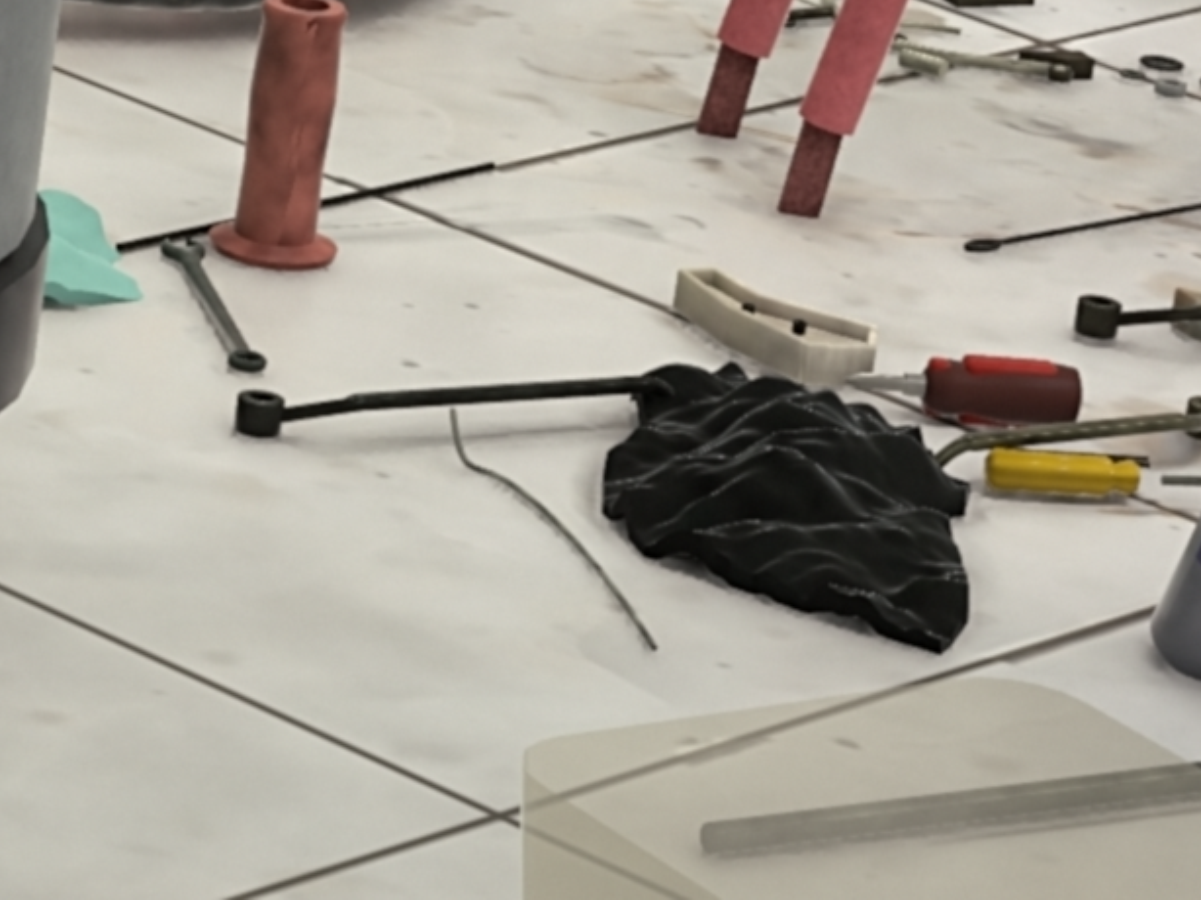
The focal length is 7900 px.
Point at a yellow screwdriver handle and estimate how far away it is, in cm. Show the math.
Location: (1065, 476)
Endpoints: (981, 468), (1140, 477)
Apparent size = sqrt((1140 - 981)**2 + (477 - 468)**2) = 159 px
True size ~ 5.0 cm
Depth = focal length * true size / apparent size = 7900 * 5.0 / 159 = 248.4 cm
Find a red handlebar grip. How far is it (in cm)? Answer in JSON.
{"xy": [284, 224], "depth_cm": 260.4}
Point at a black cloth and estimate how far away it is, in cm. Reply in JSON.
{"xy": [763, 472], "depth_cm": 240.3}
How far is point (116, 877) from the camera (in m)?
2.099
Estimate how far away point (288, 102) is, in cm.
259.1
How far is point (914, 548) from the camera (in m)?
2.394
